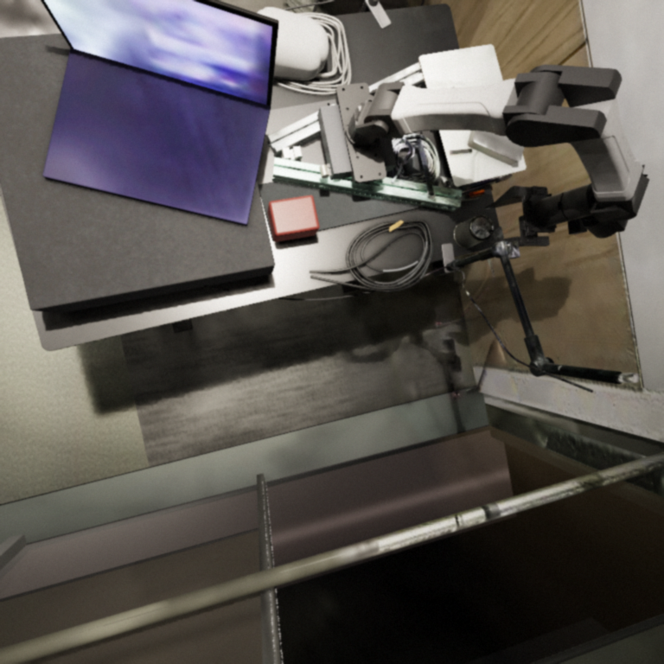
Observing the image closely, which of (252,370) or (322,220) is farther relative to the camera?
(252,370)

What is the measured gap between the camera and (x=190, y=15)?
2.005 feet

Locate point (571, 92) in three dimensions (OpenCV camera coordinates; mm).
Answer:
(338, -338, 600)

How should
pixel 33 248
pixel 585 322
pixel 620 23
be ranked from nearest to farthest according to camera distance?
pixel 33 248
pixel 620 23
pixel 585 322

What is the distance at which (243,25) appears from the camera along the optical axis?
0.61 m

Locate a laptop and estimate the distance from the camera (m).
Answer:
(184,105), 0.784 m

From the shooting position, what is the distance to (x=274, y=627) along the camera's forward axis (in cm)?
89.8

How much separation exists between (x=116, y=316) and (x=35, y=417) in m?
1.14

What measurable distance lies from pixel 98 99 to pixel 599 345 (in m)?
1.38

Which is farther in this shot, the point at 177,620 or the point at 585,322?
the point at 585,322

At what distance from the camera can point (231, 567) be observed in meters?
1.19

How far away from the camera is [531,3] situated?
1.25 m

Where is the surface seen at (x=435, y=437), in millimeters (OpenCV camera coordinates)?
(483, 495, 1991)

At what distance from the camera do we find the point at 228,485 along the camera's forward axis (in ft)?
5.97

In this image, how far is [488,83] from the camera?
3.253 feet

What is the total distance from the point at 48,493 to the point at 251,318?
1054mm

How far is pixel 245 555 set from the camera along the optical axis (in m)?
1.24

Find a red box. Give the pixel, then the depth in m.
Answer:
(293,213), 0.878 m

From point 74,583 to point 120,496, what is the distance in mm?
486

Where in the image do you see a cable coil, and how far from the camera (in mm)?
(410, 224), 1002 mm
